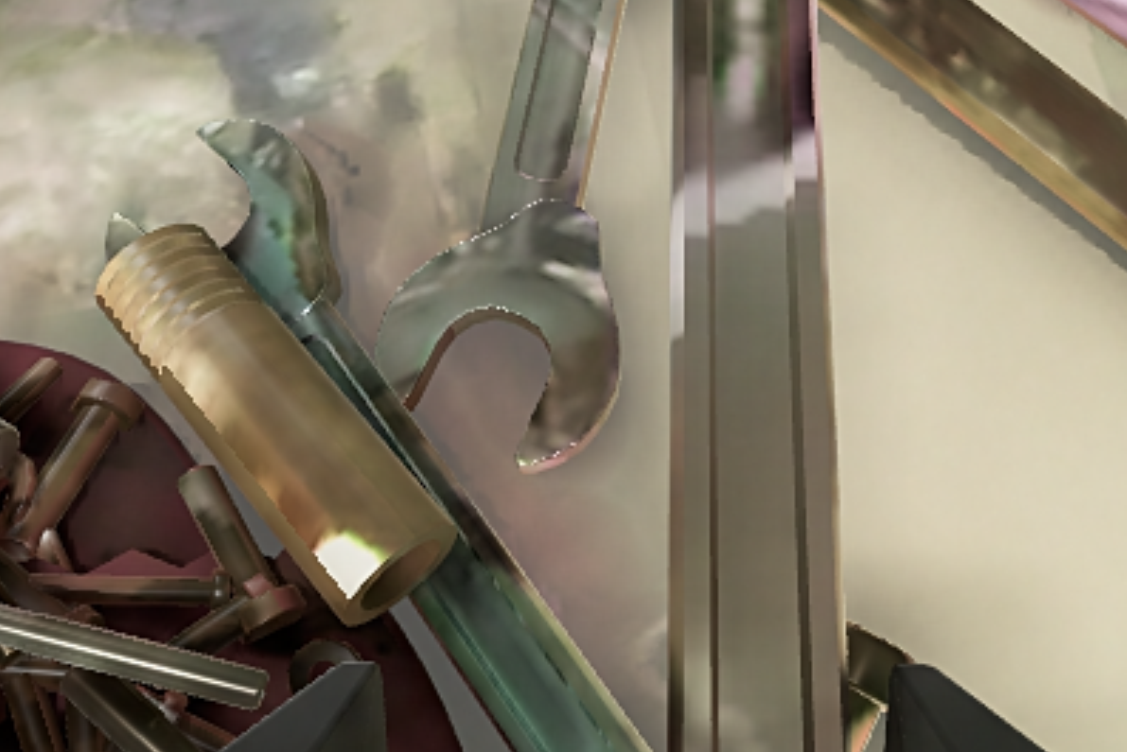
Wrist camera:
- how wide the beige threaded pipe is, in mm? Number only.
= 16
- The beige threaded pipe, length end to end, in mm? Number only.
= 56
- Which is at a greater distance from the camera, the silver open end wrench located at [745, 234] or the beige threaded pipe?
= beige threaded pipe
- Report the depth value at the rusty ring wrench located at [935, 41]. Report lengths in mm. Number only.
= 182
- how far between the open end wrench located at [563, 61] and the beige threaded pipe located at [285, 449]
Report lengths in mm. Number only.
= 73
